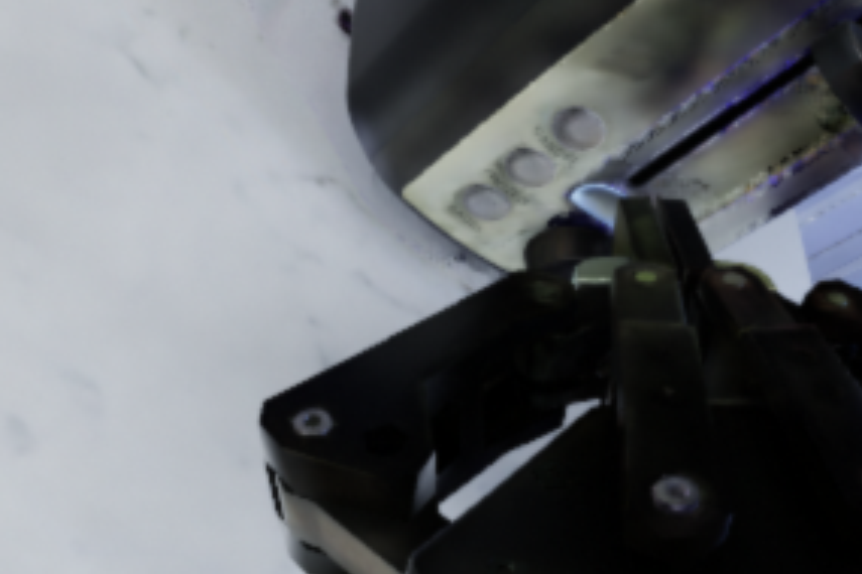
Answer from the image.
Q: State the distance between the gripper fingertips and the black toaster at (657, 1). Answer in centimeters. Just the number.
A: 5.5
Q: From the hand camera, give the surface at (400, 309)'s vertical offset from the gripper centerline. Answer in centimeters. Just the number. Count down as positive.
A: 4.4
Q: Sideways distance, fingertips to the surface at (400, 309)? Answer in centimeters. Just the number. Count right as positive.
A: -6.7
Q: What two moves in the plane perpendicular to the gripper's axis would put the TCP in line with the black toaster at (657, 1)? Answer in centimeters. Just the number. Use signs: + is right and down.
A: (0.1, -5.4)
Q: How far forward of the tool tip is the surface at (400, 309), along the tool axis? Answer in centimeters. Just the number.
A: 3.8
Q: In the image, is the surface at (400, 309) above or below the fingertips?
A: below
